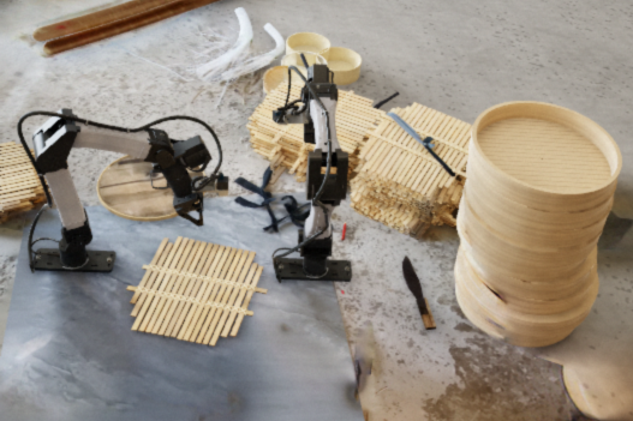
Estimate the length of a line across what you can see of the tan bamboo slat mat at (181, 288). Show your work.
True size: about 28.4 cm
Edges: (141, 280), (249, 302)
Size in the image = sqrt((249 - 141)^2 + (302 - 280)^2) = 110 px
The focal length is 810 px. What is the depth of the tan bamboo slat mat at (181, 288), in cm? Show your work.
Distance from the camera = focal length * true size / size in the image = 810 * 28.4 / 110 = 209.1 cm
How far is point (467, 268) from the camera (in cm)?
206.7
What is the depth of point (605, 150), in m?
1.937
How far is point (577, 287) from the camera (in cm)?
198.1
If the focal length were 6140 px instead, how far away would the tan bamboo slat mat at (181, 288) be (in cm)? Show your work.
Distance from the camera = focal length * true size / size in the image = 6140 * 28.4 / 110 = 1585.2 cm
